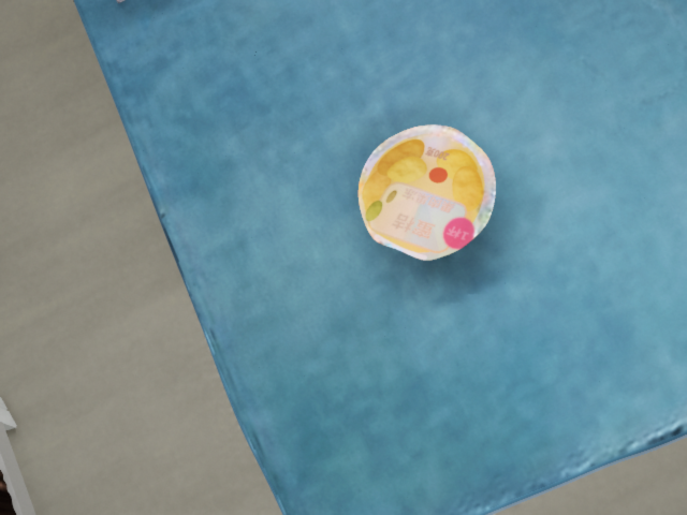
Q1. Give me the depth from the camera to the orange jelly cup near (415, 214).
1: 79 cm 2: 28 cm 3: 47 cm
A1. 1

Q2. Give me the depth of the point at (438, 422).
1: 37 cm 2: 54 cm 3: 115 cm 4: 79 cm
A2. 4

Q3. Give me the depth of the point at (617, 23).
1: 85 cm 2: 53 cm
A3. 1

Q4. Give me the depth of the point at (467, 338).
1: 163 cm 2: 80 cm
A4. 2

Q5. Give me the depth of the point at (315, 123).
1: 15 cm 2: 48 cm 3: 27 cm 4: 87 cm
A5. 4

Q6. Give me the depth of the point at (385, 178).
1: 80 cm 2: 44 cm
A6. 1

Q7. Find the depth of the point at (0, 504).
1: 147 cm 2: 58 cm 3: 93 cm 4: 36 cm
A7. 1

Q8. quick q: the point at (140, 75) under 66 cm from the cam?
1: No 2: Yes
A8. 1

